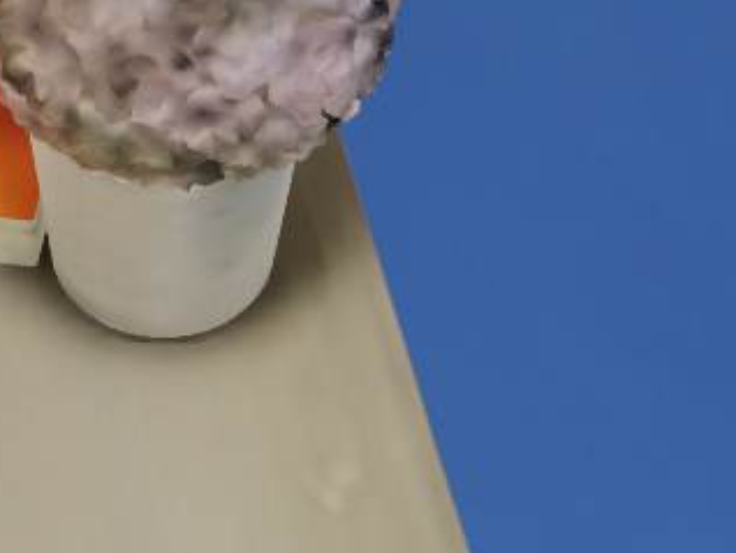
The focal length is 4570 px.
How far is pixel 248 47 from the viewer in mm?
1208

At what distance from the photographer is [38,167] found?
4.239 ft

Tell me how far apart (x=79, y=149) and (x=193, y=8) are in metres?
0.058

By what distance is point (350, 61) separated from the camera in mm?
1231

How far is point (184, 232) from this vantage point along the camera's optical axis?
1.277 metres

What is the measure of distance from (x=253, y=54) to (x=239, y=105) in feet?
0.053

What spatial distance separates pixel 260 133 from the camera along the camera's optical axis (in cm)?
122.6

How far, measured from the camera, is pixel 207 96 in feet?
3.969

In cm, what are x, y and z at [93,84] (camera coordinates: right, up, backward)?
(-7.3, 5.1, -121.5)

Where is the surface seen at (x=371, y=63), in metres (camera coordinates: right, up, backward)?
(0.001, 0.058, -1.241)

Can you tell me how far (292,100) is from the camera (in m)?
1.222

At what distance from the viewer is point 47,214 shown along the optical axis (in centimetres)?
130.6
